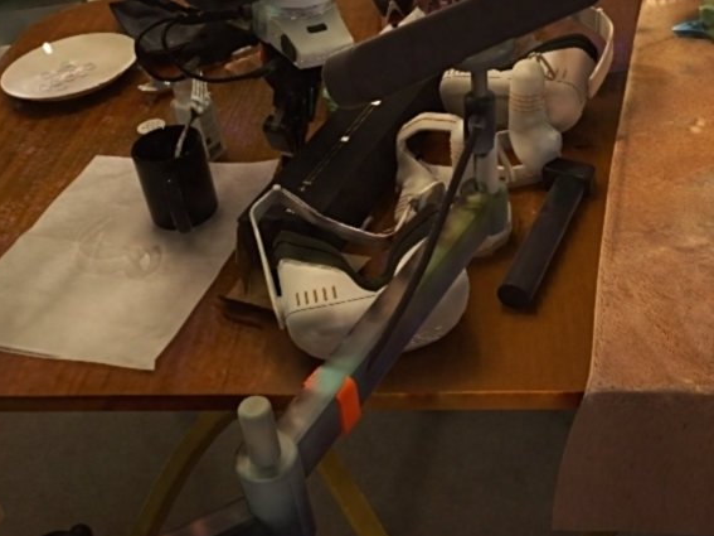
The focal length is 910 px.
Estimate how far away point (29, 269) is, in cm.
104.4
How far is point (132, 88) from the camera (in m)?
1.383
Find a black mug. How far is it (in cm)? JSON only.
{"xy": [164, 189], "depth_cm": 101.9}
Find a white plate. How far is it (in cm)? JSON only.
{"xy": [17, 76], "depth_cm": 144.1}
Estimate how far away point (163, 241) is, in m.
1.047
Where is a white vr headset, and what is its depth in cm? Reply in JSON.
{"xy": [323, 297], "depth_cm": 79.1}
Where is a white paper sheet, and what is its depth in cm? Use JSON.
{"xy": [112, 264], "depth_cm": 102.7}
